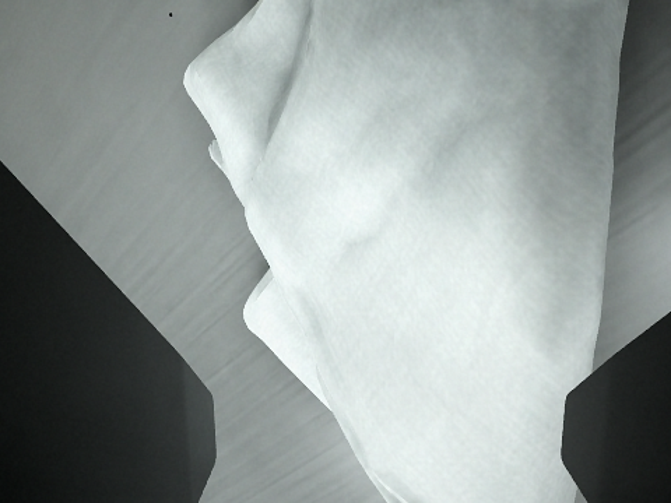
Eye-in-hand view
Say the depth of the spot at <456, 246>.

approx. 4.5 inches

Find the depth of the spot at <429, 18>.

approx. 4.5 inches

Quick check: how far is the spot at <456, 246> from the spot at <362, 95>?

approx. 1.6 inches

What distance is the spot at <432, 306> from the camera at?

approx. 4.6 inches

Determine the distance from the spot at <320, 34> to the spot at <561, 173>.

approx. 2.5 inches

